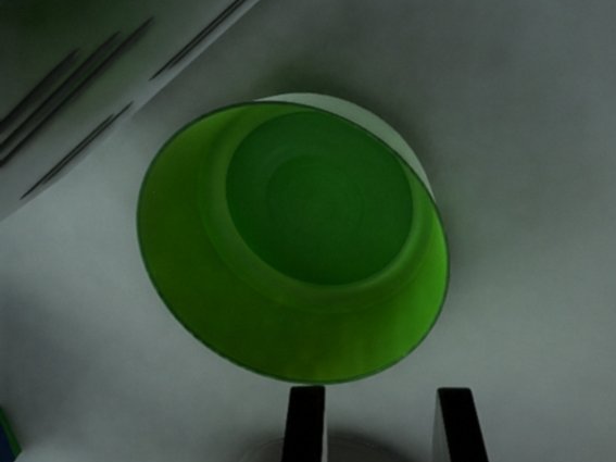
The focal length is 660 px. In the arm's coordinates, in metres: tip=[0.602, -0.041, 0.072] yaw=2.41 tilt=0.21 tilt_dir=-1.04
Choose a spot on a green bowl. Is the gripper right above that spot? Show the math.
Green bowl: pixel (303, 204)
Spot straight below the gripper: (430, 190)
Offset right in the picture ≈ -0.055 m
Offset up in the picture ≈ -0.026 m
Picture right, in the arm's axes = (cos(yaw), sin(yaw)) = (cos(2.41), sin(2.41)) = (-0.744, 0.668)
Picture up, in the arm's axes = (-sin(yaw), cos(yaw)) = (-0.668, -0.744)
Move = offset right × picture right + offset up × picture up = -0.055 × (-0.744, 0.668) + (-0.026) × (-0.668, -0.744) = (0.058, -0.017) m
Target = tip + move = (0.602, -0.041) + (0.058, -0.017) = (0.660, -0.058) m
Distance to move = √(0.058² + (-0.017)²) = 0.060 m
Lined up (within 0.02 m)? 0.060 ≥ 0.02, so no
